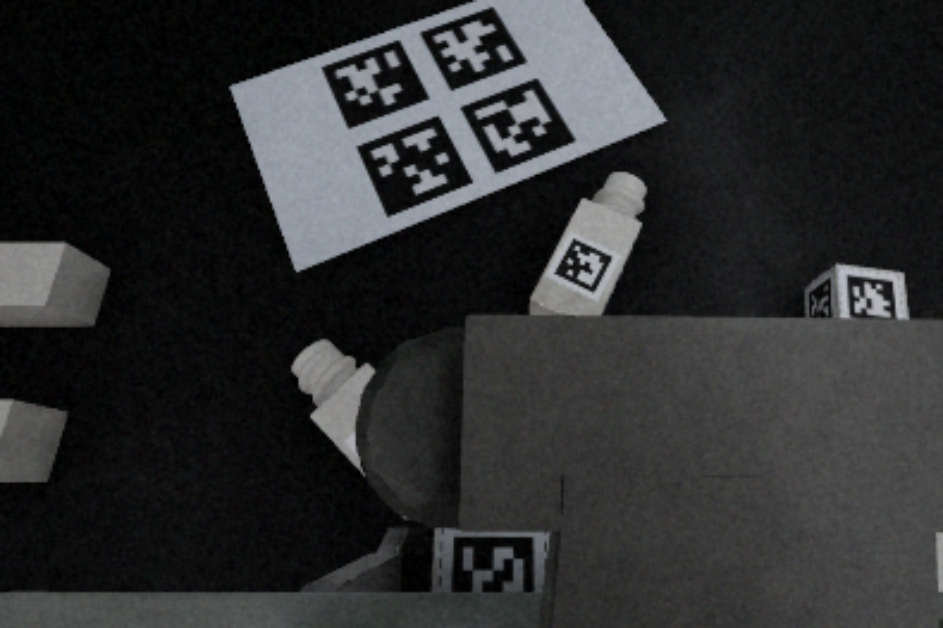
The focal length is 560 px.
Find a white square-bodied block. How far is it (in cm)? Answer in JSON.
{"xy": [600, 228], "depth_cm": 25.2}
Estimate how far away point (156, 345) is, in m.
0.26
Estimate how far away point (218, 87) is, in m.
0.32
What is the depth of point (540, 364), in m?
0.06
